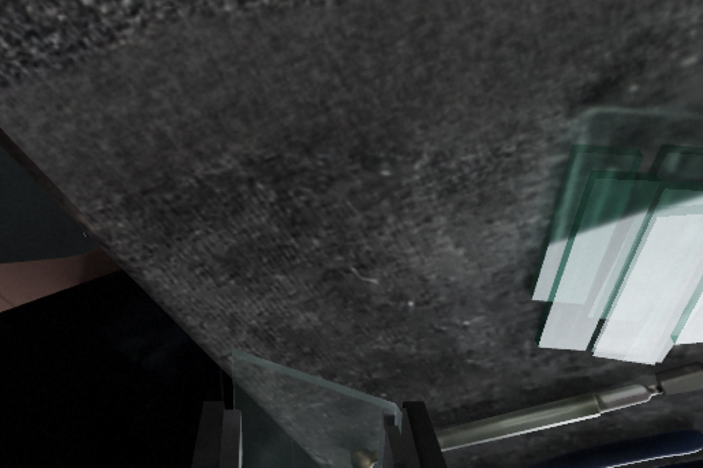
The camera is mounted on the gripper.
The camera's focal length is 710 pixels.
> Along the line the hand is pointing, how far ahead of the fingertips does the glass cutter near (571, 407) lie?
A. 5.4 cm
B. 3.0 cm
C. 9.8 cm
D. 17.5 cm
D
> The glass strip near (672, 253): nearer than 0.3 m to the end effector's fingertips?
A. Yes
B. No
A
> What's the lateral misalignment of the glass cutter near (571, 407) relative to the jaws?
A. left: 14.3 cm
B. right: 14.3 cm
B
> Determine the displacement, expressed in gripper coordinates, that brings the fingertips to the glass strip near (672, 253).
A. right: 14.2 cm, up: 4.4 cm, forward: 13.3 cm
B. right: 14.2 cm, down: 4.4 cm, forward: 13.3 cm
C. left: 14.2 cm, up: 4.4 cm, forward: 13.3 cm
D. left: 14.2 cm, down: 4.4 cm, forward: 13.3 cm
B
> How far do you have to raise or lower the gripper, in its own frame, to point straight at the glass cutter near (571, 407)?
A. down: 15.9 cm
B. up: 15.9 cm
A
